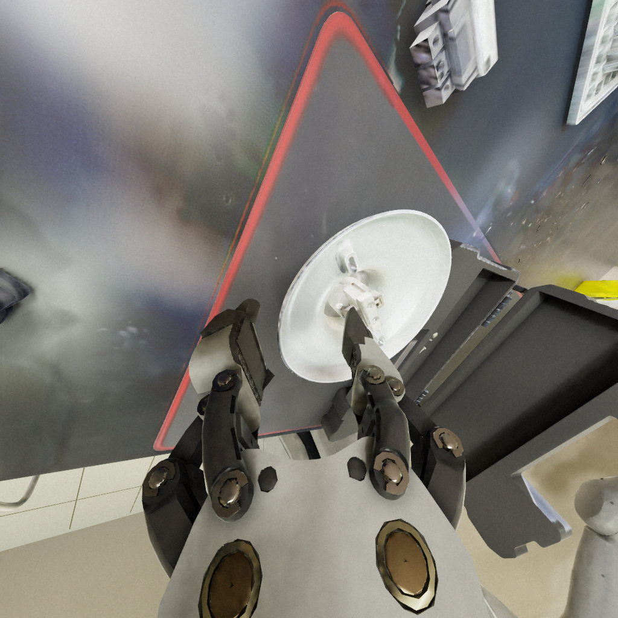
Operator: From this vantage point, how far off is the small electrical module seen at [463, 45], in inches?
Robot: roughly 4 inches
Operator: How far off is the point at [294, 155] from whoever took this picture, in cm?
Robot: roughly 11 centimeters
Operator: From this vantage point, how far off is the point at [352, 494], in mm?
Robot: roughly 53 millimeters
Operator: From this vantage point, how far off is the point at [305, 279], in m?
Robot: roughly 0.11 meters
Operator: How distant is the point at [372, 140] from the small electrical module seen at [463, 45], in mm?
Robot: roughly 51 millimeters
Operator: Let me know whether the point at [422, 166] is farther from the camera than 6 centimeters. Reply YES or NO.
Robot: YES
